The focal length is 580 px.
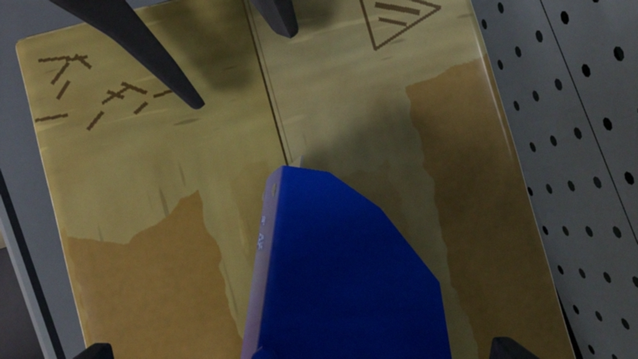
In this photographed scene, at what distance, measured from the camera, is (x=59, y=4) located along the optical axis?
123 millimetres

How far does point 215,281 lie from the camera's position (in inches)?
7.11

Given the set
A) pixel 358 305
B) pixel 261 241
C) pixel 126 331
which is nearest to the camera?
pixel 358 305

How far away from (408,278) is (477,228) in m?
0.071

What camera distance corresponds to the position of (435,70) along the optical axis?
0.190m

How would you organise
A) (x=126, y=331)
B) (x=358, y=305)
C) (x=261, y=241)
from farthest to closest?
1. (x=126, y=331)
2. (x=261, y=241)
3. (x=358, y=305)

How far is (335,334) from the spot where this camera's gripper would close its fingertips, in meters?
0.014

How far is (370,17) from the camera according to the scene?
0.622ft

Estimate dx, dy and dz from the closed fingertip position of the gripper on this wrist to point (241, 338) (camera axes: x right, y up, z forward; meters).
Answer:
(-0.021, -0.015, 0.071)

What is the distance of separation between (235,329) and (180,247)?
0.100ft

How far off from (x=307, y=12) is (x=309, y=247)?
0.316ft

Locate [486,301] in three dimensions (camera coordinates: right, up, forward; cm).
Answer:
(5.3, -3.9, 18.5)

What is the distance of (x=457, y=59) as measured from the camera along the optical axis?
0.190 m

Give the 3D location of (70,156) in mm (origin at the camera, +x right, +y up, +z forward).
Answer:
(-77, 7, 180)

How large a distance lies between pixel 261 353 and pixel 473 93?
0.115 metres

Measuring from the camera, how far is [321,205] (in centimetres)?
12.2

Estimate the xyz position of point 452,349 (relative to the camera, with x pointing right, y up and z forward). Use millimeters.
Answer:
(42, -54, 183)

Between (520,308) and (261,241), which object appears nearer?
(261,241)

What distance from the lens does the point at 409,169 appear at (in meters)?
0.187

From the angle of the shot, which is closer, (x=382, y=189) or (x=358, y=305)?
(x=358, y=305)

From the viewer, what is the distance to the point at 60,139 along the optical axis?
18.0cm

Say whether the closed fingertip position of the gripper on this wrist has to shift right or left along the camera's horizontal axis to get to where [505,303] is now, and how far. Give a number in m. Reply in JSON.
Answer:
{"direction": "right", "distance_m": 0.062}

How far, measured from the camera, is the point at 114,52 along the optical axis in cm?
18.4

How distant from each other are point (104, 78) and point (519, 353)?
0.146m

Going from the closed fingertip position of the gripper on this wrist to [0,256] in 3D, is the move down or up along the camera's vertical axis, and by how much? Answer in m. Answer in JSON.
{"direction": "down", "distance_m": 0.106}

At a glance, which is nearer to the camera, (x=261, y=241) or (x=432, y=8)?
(x=261, y=241)
